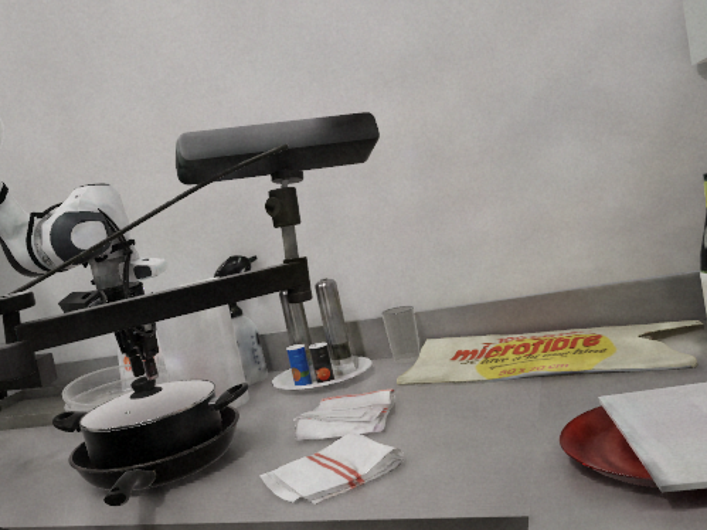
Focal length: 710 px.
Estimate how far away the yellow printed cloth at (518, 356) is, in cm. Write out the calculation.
Physical size ~ 47.1 cm
Edge pixels: (413, 364), (668, 346)
Size in pixels = sqrt((668 - 413)**2 + (364 - 346)**2) = 256 px
Depth = focal length * physical size / size in pixels = 710 * 47.1 / 256 = 130.6 cm
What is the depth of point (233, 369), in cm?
154.7
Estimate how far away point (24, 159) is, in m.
1.99
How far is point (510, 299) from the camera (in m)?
1.54
